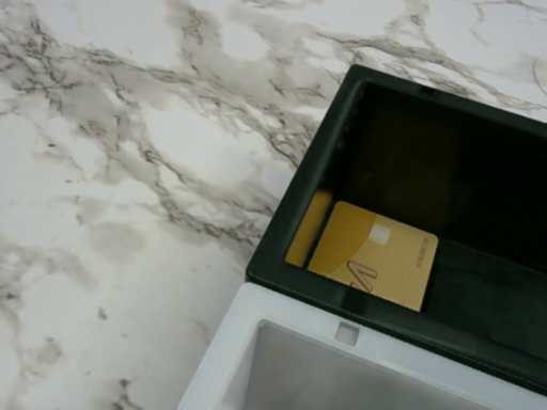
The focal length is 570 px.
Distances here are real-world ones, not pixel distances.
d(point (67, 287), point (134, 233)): 4.0 centimeters
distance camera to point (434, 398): 16.4 centimeters
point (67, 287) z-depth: 25.6 centimeters
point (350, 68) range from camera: 24.7 centimeters
